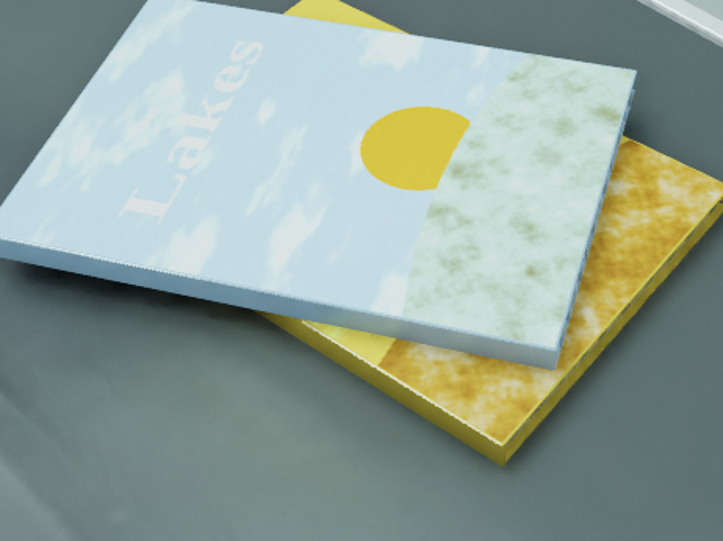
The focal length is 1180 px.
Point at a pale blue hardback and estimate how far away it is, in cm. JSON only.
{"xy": [493, 205], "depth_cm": 43.7}
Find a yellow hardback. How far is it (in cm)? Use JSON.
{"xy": [476, 394], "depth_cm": 40.0}
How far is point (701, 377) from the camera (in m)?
0.419
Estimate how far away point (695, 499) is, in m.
0.389
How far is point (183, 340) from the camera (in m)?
0.433
